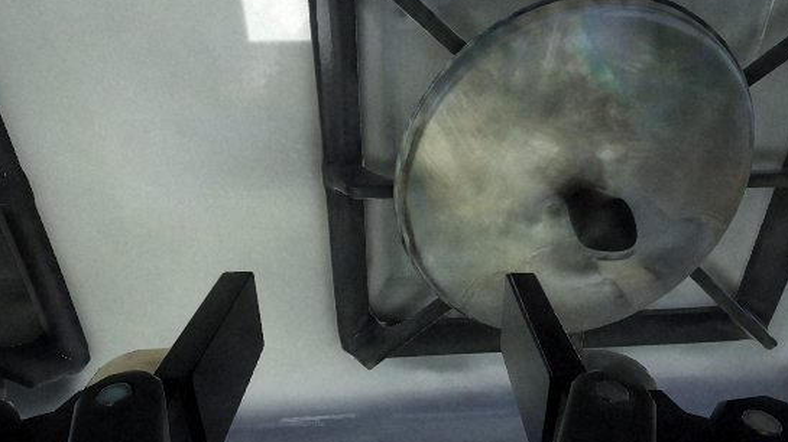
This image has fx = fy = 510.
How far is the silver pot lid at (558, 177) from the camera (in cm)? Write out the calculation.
Actual size ~ 15.4 cm
Endpoints: (439, 297), (711, 26)
Size in the image = sqrt((711 - 439)**2 + (297 - 26)**2) = 384 px
Depth = focal length * actual size / size in the image = 510 * 15.4 / 384 = 20.5 cm
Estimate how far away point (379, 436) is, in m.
0.325
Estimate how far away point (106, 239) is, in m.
0.262
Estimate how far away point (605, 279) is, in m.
0.235
